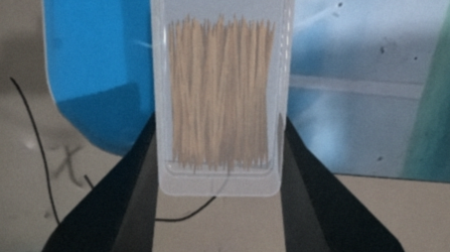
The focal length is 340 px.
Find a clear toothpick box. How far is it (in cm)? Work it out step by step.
Location: (203, 46)
Edge pixels: (154, 82), (289, 82)
Size in the image = 289 - 154 = 135 px
Physical size ≈ 5.4 cm
Depth = focal length · physical size / size in the image = 340 · 5.4 / 135 = 13.6 cm
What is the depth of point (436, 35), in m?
0.19
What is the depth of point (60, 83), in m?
0.20
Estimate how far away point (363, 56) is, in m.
0.20
